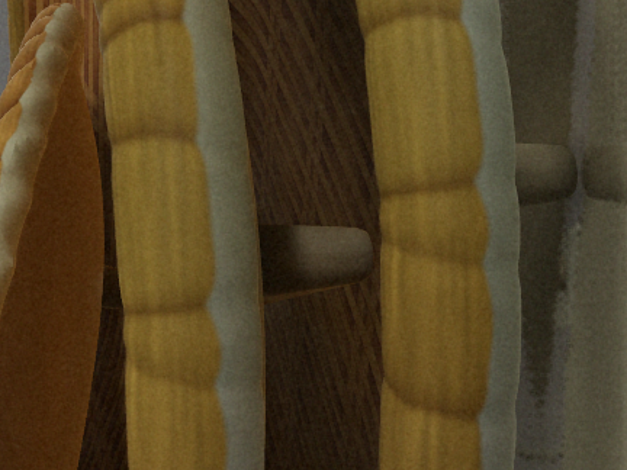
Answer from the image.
(1) How far into the scene is the spot at x=562, y=32, counting from the camera? Answer in a sentence.
Solution: The spot at x=562, y=32 has a depth from the camera of 4.7 inches.
(2) Distance of the small orange woven plate at x=47, y=287 from the lens? Answer in a sentence.
Solution: The small orange woven plate at x=47, y=287 lies at roughly 5.6 inches from the camera.
(3) How far is the spot at x=589, y=115 from where the picture was taken? Answer in a sentence.
Solution: The depth of the spot at x=589, y=115 is 4.3 inches.
(4) Say which is nearer to the lens: the spot at x=44, y=241 or the spot at x=402, y=256. Answer in a sentence.
Solution: Checking the spot at x=44, y=241 against the spot at x=402, y=256, the one with less depth is the spot at x=402, y=256.
(5) Give me the range from the camera to the spot at x=395, y=34. Answer in a sentence.
Solution: As far as I can tell, the spot at x=395, y=34 is 3.2 inches from the camera.
(6) Need depth of the spot at x=362, y=270 from the camera. Answer in a sentence.
Solution: In this image, the depth of the spot at x=362, y=270 is roughly 4.5 inches.
